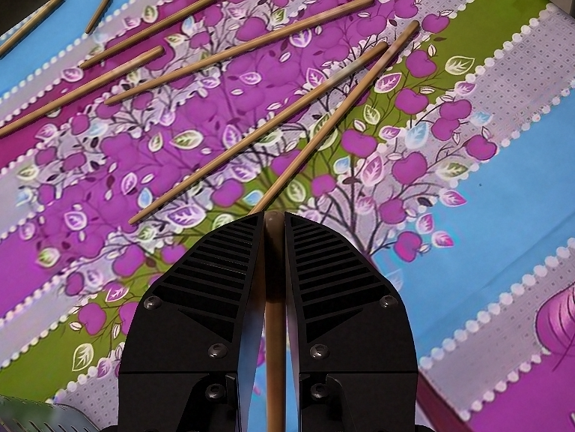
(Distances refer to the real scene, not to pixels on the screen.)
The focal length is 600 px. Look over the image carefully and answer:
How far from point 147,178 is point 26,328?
141mm

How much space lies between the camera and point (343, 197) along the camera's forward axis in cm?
41.3

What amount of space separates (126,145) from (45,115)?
9.2cm

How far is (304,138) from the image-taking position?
43.9cm

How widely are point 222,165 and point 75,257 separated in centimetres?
13.1

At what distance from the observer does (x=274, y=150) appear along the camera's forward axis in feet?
1.451

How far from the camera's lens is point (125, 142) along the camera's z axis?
0.482 m

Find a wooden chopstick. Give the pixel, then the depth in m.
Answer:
(359,61), 0.443 m

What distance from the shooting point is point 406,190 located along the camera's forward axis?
0.403 metres

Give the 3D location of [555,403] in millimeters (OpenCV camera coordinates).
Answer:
(148, 103, 333)

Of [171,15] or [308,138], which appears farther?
[171,15]

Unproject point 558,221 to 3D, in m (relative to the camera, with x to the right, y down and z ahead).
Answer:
(0.165, 0.003, 0.369)

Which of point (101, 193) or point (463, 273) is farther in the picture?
point (101, 193)

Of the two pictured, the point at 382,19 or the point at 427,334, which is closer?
the point at 427,334

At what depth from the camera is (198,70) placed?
490 millimetres

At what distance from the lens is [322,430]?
0.358ft

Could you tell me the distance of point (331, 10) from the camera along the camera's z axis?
0.468 metres

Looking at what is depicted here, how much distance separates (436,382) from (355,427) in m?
0.271
